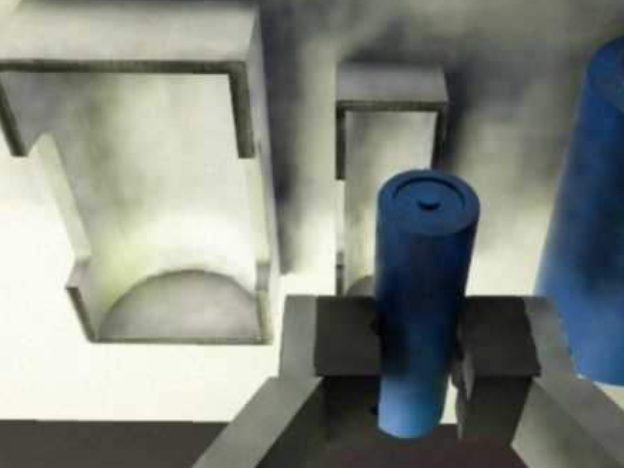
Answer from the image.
Q: Distance from camera to point (236, 290): does it exceed 7cm?
A: yep
Q: is the thin blue cylinder @ (420, 203) more distant from the lens than point (266, 63)
A: nope
Q: Let me know the depth of point (20, 106).
A: 11cm
Q: What distance separates point (527, 112) from the camera?
A: 13cm
